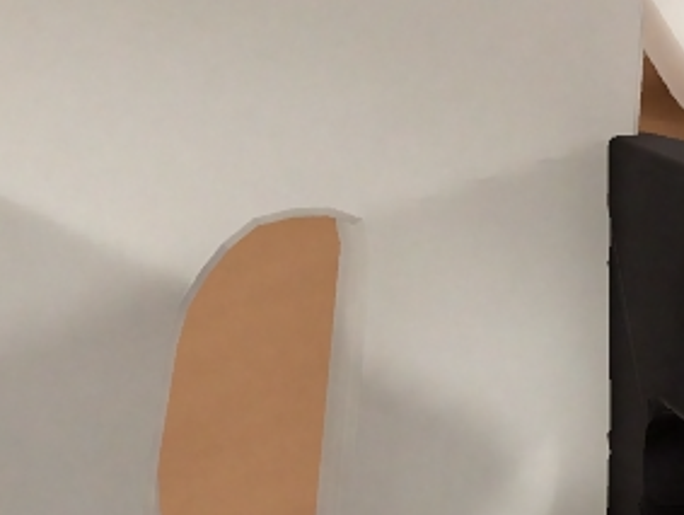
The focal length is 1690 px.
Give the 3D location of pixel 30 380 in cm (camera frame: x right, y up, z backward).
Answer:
(-1.4, -0.6, -7.5)

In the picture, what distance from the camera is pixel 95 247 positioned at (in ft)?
0.25

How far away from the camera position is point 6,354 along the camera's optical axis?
7.5 cm

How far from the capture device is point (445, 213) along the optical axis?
7.6 centimetres

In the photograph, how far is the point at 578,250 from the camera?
77mm

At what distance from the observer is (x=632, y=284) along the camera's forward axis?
7.3 centimetres

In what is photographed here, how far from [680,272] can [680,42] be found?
11.2 centimetres

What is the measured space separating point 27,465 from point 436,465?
1.8 centimetres

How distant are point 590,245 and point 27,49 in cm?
2.7

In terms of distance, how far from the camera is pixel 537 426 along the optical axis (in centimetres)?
7.7

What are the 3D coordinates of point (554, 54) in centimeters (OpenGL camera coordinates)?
(0.9, 0.9, -7.6)

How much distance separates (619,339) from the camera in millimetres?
75

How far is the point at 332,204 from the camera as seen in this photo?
0.249 ft

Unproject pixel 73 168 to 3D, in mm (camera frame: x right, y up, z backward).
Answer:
(-12, 4, -75)

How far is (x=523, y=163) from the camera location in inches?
3.01
